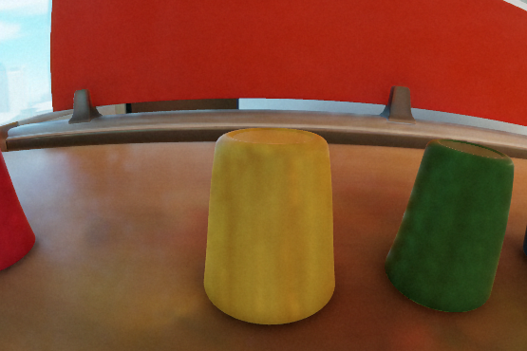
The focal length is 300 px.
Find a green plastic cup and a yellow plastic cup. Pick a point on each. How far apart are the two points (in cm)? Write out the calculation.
Green plastic cup: pixel (443, 223), depth ≈ 13.1 cm
Yellow plastic cup: pixel (272, 284), depth ≈ 13.0 cm
Offset in the image plane ≈ 9.0 cm
Depth offset = 13.1 - 13.0 = 0.1 cm
Straight-line distance = √(offset in the image plane² + depth offset²) = √(9.0² + 0.1²) = 9.0 cm
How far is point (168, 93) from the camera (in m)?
0.552
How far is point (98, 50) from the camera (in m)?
0.512
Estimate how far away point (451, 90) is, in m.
0.538
